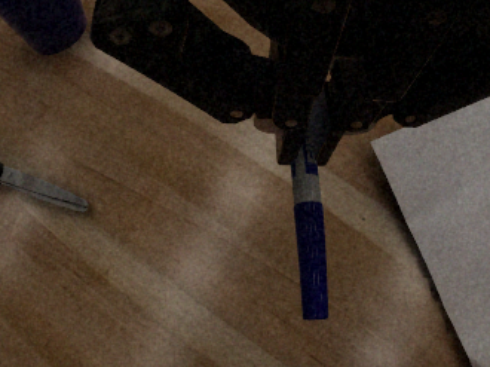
The along-axis distance from the fingertips to the blue pen holder near x=49, y=30 works out to 67 millimeters.
The end effector points straight at the blue pen holder near x=49, y=30 after shifting 181 millimeters to the left and 156 millimeters up.
For the fingers to line up with the scissors near x=58, y=196, the hand should shift 158 millimeters to the left.
Depth-wise, along the approach, the scissors near x=58, y=196 lies in front of the fingers by 97 millimeters.
